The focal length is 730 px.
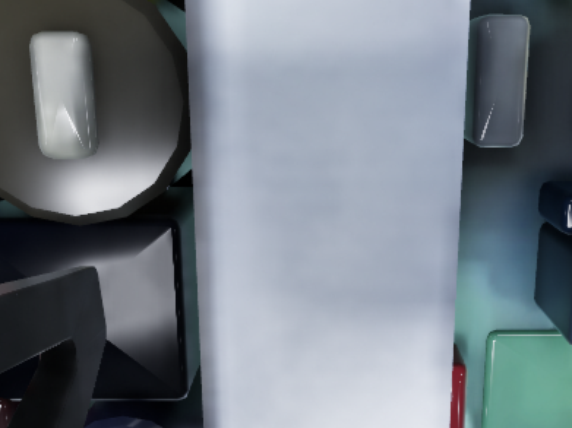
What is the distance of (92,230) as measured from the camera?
0.18m

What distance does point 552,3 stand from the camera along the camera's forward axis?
0.20m

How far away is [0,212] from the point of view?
186mm

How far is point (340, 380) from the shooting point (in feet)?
0.53

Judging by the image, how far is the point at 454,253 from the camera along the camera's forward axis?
0.15m

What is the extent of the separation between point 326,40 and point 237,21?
18mm

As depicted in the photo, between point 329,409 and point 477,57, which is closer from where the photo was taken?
point 329,409

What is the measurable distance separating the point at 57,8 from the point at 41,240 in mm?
54

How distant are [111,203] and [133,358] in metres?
0.04

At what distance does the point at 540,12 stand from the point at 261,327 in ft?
0.40

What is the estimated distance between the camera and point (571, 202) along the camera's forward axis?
0.19 meters

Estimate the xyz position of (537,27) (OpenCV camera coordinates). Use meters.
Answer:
(0.071, -0.053, 0.205)

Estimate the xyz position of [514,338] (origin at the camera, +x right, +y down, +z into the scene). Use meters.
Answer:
(0.071, 0.039, 0.222)

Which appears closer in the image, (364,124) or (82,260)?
(364,124)

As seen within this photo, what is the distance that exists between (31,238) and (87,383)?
70 millimetres

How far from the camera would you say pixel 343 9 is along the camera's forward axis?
145mm

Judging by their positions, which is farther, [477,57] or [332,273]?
[477,57]

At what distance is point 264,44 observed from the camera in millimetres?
147

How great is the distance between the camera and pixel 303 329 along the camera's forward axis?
0.16m

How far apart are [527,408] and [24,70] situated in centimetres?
17.4

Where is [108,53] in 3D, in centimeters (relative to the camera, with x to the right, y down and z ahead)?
(-3.9, -3.6, 16.7)
